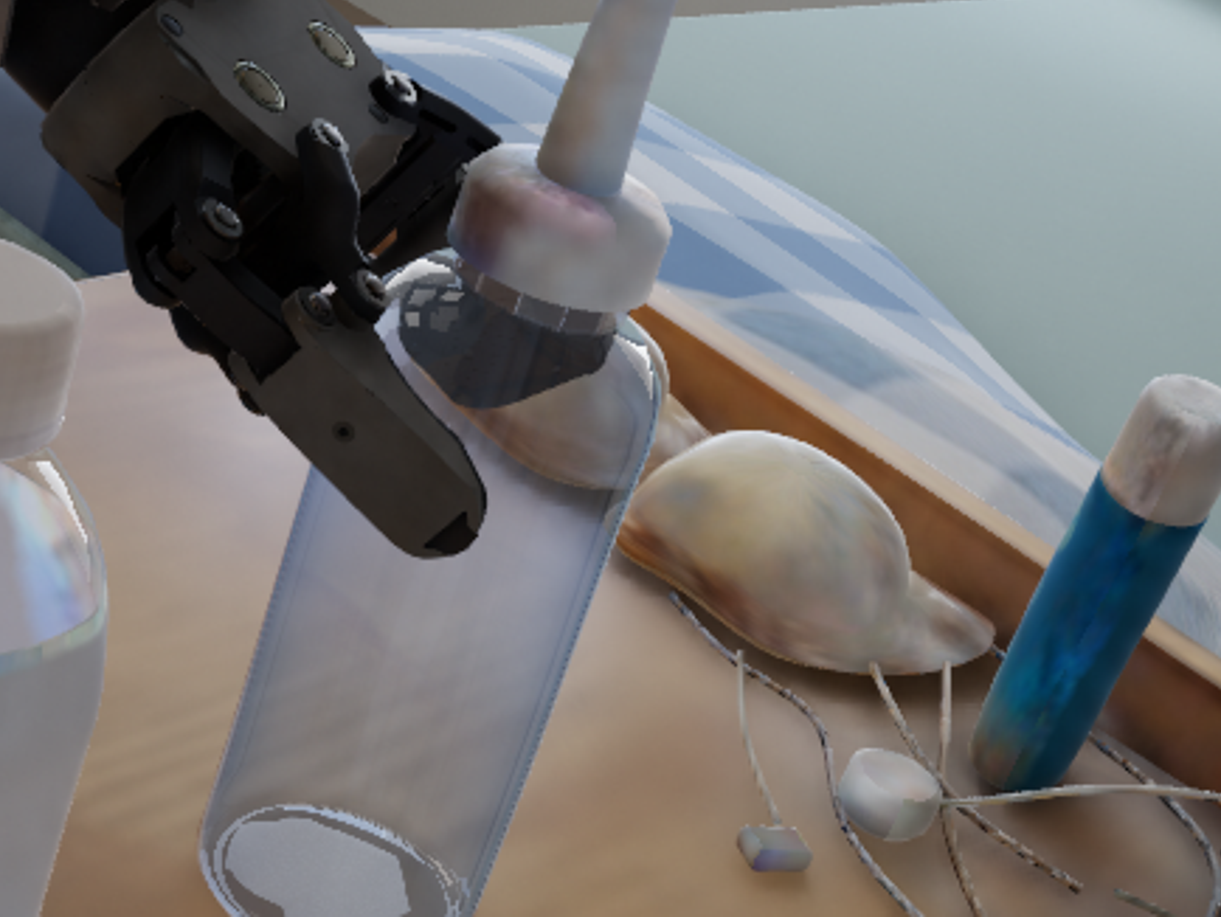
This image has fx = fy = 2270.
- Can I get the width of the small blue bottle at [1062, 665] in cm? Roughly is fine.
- I'd put it at 3 centimeters.
